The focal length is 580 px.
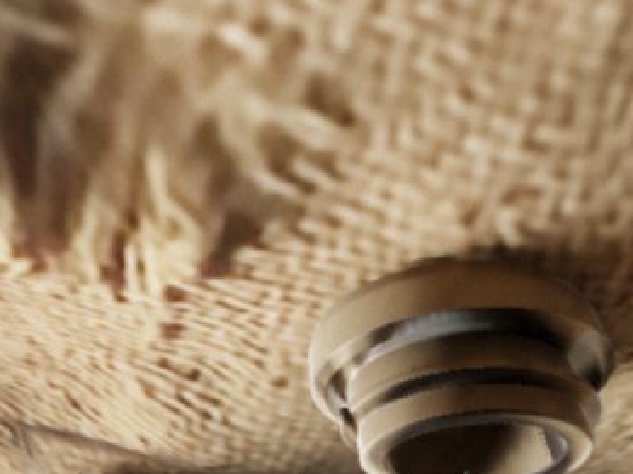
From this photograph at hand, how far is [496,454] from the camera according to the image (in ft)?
0.405

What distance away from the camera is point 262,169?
0.291 feet

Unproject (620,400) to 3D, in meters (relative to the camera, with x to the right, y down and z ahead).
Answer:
(0.069, 0.037, 0.149)

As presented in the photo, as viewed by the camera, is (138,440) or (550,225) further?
(138,440)

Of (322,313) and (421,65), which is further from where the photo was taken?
(322,313)

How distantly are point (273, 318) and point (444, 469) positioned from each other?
0.045 metres

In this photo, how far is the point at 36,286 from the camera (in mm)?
105

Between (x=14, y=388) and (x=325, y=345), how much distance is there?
0.097 m

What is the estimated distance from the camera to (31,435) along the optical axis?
16.5 cm

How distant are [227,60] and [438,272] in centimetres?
5.1

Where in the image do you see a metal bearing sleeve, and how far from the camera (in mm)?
(395, 374), 103 mm

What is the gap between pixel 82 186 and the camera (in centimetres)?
8.7

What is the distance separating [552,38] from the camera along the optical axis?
0.082 metres

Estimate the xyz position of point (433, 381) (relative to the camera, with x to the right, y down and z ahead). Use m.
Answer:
(0.018, 0.023, 0.098)

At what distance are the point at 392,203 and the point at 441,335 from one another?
2.4cm

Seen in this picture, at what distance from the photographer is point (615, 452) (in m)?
0.166

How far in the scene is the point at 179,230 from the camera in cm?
9.2

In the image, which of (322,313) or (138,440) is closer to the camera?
(322,313)
